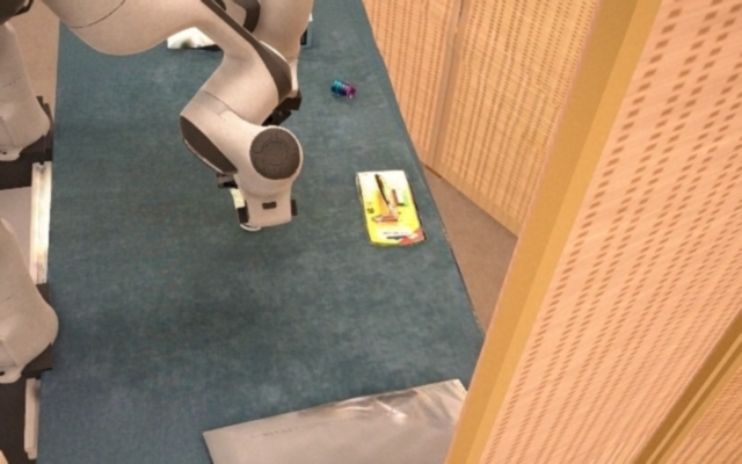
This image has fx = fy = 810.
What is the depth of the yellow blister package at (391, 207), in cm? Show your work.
Actual size ≈ 11.1 cm
Endpoints: (363, 213), (417, 202)
Size in the image = √((417 - 363)² + (213 - 202)²) = 55 px
Depth = focal length × actual size / size in the image = 810 × 11.1 / 55 = 163.5 cm
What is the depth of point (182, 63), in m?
1.788
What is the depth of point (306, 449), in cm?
116.4
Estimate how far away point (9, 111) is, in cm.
150.2
